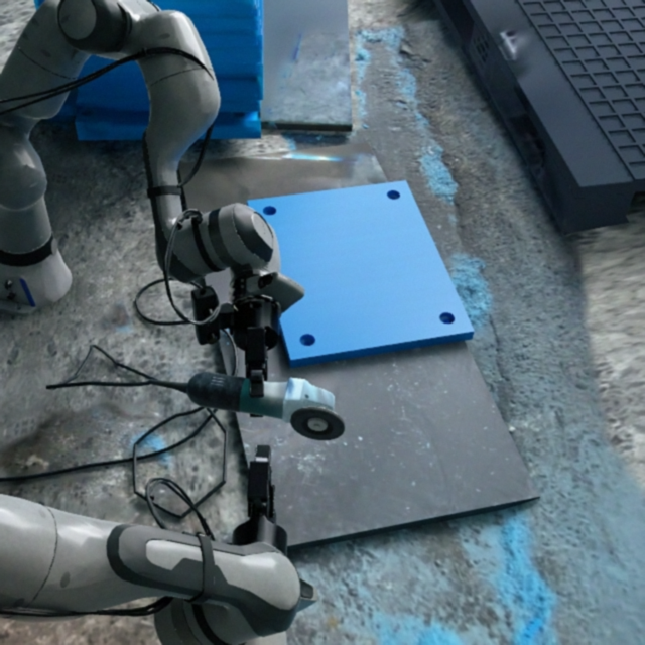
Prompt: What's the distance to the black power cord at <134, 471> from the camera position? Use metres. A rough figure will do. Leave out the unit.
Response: 1.6

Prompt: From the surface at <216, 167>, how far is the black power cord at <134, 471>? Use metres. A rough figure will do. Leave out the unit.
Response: 0.8

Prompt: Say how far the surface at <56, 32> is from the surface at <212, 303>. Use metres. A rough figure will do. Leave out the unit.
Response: 0.5

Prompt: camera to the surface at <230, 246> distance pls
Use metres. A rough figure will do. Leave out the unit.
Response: 1.4

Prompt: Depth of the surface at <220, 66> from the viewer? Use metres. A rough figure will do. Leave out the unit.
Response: 2.0

